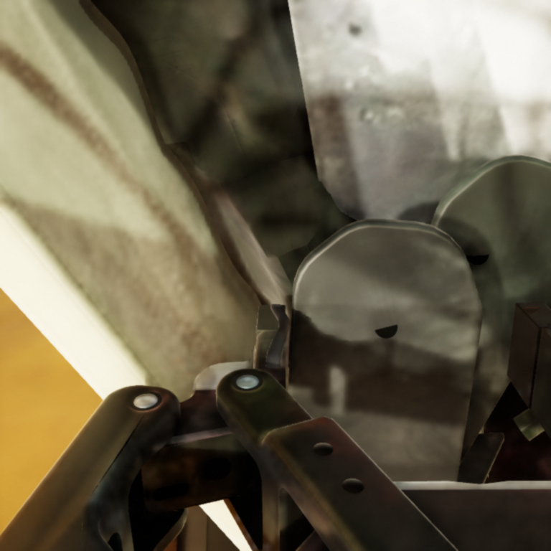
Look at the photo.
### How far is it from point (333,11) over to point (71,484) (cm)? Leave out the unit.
11.3

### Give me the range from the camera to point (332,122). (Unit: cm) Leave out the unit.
16.5

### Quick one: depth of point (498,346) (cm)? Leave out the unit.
17.5

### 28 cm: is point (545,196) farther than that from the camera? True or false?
false

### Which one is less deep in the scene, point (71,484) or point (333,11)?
point (71,484)

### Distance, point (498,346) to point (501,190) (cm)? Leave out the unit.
4.2

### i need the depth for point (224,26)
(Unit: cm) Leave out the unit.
15.7

